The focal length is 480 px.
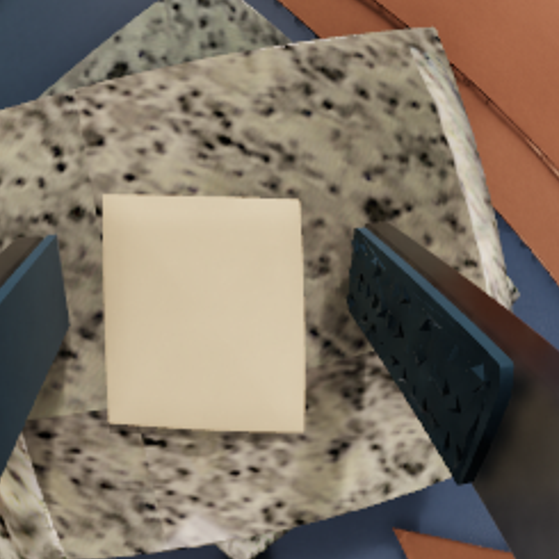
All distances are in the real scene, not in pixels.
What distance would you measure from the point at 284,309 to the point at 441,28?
0.424 ft

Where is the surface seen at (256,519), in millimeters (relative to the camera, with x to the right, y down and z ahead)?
(-3, 55, 103)

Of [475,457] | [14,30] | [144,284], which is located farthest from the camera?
[14,30]

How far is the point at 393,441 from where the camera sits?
0.11 meters

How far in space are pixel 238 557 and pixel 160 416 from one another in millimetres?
60

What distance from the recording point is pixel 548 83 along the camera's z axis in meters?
0.17

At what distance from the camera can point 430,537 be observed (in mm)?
153

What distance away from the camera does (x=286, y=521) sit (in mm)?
104

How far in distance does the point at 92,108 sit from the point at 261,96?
0.04m

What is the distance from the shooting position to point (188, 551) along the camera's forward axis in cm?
14.1

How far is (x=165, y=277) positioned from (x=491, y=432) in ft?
0.22

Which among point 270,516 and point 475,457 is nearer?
point 475,457

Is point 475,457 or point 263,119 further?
point 263,119

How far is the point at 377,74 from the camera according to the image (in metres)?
0.11

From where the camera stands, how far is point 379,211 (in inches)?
4.29

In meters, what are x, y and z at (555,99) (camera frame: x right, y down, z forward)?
(0.116, -0.068, 0.166)

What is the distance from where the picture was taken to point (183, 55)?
0.405ft

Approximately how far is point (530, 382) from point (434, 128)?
8.2 cm

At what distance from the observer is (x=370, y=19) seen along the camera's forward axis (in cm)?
15.5

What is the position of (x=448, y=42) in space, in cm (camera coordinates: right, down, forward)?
(6.7, -8.5, 15.8)

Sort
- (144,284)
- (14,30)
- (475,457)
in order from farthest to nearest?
(14,30) → (144,284) → (475,457)

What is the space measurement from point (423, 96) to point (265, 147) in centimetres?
4.4
